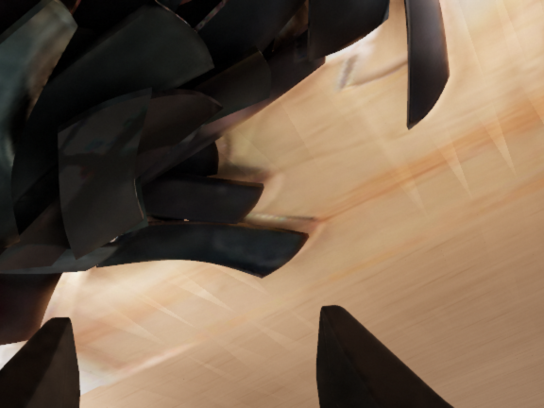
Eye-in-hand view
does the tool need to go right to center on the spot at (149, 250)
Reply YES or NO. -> NO.
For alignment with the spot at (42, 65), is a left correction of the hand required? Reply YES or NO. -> YES.
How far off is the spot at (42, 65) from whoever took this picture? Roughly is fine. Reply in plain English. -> Its depth is about 0.12 meters.
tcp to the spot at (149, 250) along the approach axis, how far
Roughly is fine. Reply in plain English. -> 0.09 meters in the pointing direction.
